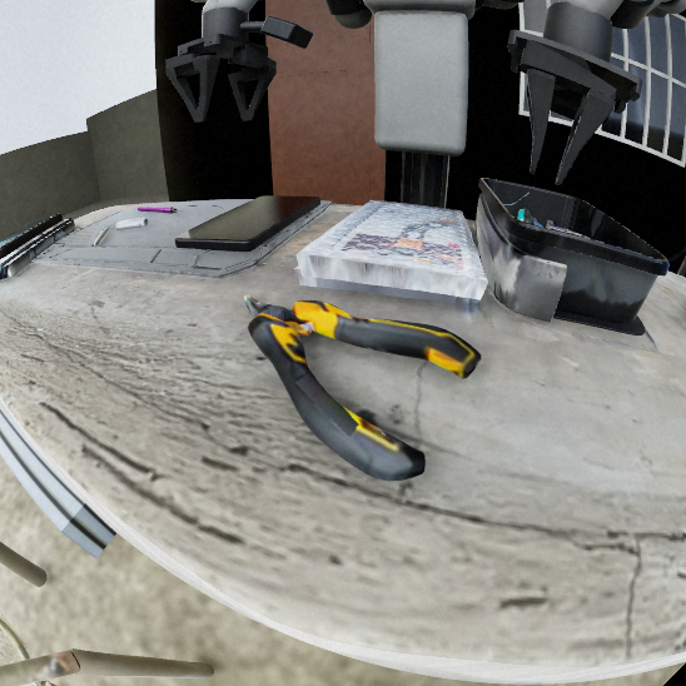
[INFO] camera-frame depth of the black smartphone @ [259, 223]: 0.263 metres.
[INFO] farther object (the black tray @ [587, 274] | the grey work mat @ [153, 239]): The grey work mat.
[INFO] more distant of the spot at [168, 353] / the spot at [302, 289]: The spot at [302, 289].
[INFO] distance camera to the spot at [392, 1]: 0.357 metres.
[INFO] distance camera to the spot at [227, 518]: 0.080 metres.
